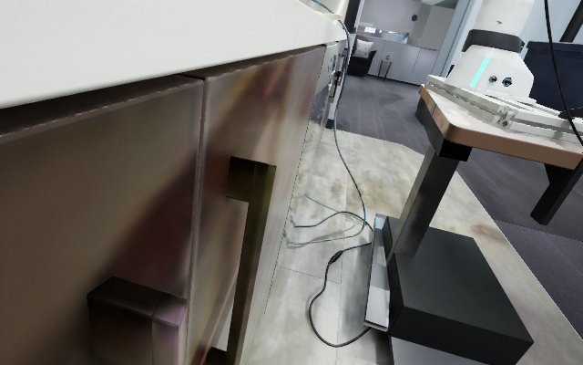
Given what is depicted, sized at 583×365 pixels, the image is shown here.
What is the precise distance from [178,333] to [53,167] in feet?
0.173

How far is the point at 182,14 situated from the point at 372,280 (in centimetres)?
104.5

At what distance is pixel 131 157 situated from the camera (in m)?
0.090

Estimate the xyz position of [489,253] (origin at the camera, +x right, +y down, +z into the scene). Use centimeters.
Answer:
(101.8, 36.3, 157.2)

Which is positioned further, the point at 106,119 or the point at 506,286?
the point at 506,286

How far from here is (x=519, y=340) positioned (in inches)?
32.39

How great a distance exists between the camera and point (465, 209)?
78.04 inches

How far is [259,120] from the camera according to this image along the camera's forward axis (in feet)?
0.746

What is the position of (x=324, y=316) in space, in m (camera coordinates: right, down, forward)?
(0.113, 0.452, 1.036)

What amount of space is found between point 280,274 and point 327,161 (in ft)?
4.079

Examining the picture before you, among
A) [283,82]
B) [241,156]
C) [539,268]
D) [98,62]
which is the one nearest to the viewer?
[98,62]

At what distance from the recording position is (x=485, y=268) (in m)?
1.068

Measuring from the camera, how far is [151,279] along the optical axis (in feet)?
0.404

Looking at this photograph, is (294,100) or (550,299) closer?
(294,100)

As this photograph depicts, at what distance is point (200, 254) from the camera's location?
0.577ft

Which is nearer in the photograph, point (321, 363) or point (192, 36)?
point (192, 36)

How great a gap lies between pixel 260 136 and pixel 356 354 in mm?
915

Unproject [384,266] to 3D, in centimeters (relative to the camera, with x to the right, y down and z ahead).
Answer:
(33.3, 30.0, 109.1)

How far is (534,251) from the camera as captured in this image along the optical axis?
1675 millimetres

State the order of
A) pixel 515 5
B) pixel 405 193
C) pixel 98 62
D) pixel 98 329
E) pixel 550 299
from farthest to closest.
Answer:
pixel 405 193
pixel 550 299
pixel 515 5
pixel 98 329
pixel 98 62

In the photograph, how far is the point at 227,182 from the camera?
7.47 inches

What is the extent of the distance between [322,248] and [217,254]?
1.185m

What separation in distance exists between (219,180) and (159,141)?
0.072 m
